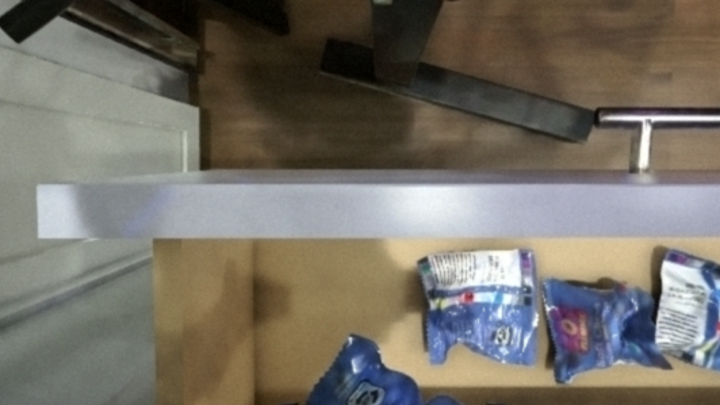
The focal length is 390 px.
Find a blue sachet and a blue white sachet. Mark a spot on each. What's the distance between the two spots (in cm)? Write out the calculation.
Blue sachet: at (501, 285), depth: about 25.1 cm
Blue white sachet: at (694, 317), depth: about 24.5 cm
Offset across the image: about 12.0 cm
Depth offset = 25.1 - 24.5 = 0.6 cm
Straight-line distance = sqrt(offset across the image^2 + depth offset^2) = sqrt(12.0^2 + 0.6^2) = 12.0 cm
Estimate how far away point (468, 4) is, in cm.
101.1
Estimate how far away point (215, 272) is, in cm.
20.2
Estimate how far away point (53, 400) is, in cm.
27.2
